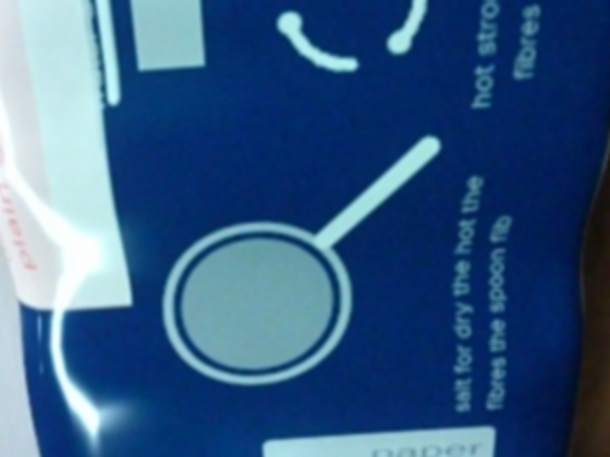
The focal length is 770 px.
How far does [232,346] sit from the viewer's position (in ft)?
0.231

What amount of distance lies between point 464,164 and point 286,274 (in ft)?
0.059

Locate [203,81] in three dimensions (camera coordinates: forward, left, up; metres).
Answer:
(0.059, 0.008, 0.011)

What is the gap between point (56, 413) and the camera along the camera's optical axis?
74 millimetres

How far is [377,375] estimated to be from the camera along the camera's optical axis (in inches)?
2.81

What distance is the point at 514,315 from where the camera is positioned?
0.069 meters

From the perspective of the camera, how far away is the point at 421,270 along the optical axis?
6.8 cm

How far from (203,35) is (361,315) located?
1.11 inches

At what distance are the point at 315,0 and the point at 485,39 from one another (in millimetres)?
13

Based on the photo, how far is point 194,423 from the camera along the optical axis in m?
0.074

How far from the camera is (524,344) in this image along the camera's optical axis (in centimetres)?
7.0

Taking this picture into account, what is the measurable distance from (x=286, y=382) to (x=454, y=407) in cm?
1.6

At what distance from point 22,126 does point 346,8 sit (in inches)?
1.06

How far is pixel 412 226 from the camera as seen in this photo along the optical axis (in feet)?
0.214

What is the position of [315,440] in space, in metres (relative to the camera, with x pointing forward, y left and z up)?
(0.075, -0.001, -0.020)

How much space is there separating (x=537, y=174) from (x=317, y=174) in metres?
0.018

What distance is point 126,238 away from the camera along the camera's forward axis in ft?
0.214

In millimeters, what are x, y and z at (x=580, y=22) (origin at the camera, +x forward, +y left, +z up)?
(57, -21, 16)
